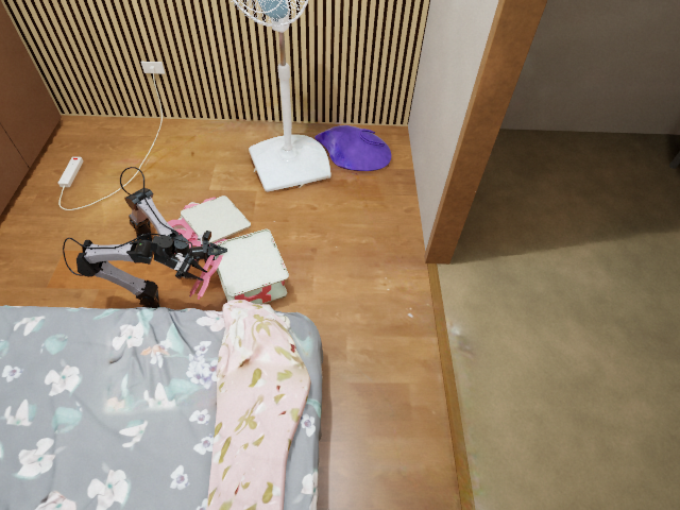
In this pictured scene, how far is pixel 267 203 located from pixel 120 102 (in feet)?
4.00

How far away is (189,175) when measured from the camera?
2631mm

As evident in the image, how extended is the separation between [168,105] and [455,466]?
2.56 meters

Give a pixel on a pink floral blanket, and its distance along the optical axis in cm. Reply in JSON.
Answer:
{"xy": [258, 463], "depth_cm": 141.1}

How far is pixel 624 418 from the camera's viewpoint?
1852 mm

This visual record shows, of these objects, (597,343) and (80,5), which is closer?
(597,343)

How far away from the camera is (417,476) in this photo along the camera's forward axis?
1694mm

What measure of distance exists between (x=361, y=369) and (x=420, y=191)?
107.0 centimetres

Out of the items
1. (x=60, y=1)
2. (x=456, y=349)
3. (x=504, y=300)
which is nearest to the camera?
(x=456, y=349)

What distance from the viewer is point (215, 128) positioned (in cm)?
290.6

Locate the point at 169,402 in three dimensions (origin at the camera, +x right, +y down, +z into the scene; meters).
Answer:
(-0.584, 0.504, 1.577)

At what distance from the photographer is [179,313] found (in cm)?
179.7

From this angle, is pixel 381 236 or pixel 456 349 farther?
pixel 381 236

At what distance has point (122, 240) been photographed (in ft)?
7.63

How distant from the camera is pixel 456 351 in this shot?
2008 mm

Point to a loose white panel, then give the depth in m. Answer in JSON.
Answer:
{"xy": [215, 210], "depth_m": 2.422}

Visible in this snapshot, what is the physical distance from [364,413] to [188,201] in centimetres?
147.1

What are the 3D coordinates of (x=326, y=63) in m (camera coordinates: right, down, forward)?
(-0.076, -1.103, 2.648)

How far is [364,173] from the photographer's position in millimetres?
2694
